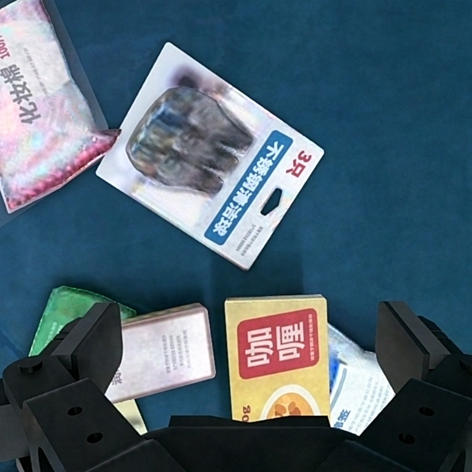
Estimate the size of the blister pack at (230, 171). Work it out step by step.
Real span ≈ 16.3 cm
Endpoints: (131, 107), (287, 209)
Apparent span = √((287 − 131)² + (209 − 107)²) = 186 px
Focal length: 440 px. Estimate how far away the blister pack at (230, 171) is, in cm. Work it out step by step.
Depth = focal length × real span ÷ apparent span = 440 × 16.3 ÷ 186 = 38.6 cm
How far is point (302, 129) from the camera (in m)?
0.384
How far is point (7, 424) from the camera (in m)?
0.097
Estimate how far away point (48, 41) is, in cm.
37.4
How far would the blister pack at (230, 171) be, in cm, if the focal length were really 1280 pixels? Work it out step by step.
Depth = focal length × real span ÷ apparent span = 1280 × 16.3 ÷ 186 = 112.2 cm
